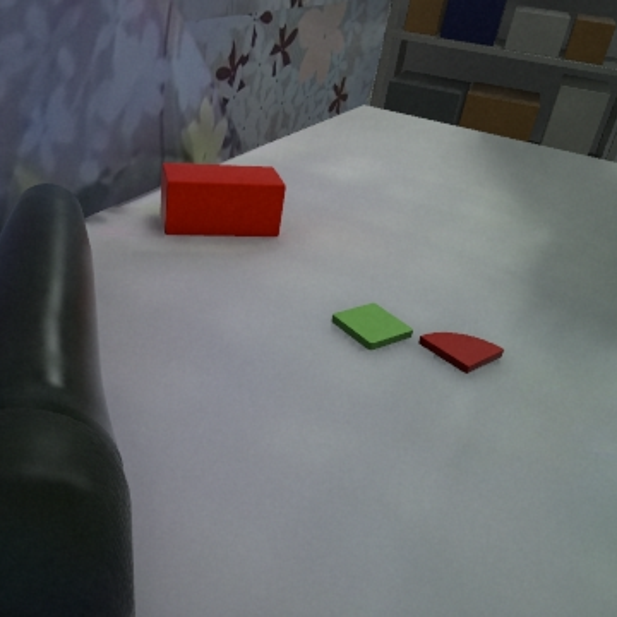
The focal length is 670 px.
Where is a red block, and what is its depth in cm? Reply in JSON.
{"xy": [237, 199], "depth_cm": 34.0}
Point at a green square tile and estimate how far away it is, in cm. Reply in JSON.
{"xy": [369, 326], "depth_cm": 27.9}
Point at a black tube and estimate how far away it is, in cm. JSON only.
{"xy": [28, 353], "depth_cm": 16.8}
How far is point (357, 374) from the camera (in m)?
0.256
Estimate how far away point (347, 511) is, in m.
0.195
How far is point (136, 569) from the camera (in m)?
0.170
